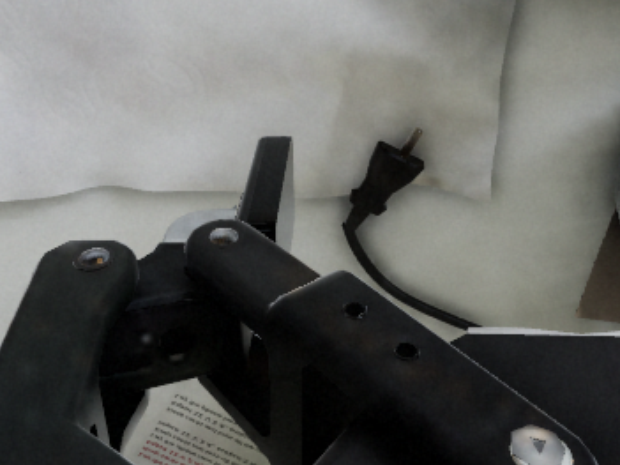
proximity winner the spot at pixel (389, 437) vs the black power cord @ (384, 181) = spot at pixel (389, 437)
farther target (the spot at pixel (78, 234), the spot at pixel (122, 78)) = spot at pixel (78, 234)
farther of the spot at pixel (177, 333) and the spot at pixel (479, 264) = spot at pixel (479, 264)
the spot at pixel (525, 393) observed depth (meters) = 0.091
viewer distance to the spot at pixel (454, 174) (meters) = 0.362
